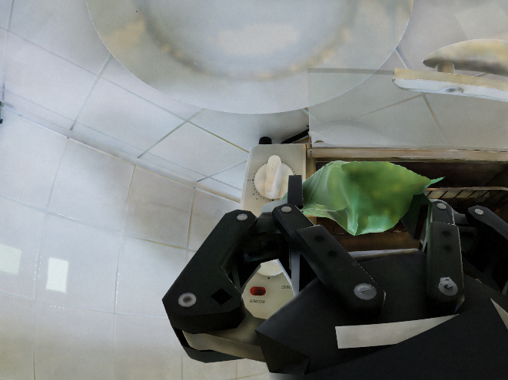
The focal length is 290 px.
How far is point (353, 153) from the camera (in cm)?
29.7
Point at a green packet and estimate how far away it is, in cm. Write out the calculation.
Pixel: (351, 198)
Opposite edges: (372, 232), (373, 161)
Size in the image = sqrt((373 - 372)^2 + (232 - 161)^2) = 71 px
Actual size: about 3.6 cm
Distance = focal length * actual size / size in the image = 290 * 3.6 / 71 = 14.7 cm
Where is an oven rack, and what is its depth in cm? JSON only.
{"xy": [466, 188], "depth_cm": 28.7}
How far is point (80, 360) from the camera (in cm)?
24.8
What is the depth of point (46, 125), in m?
0.283
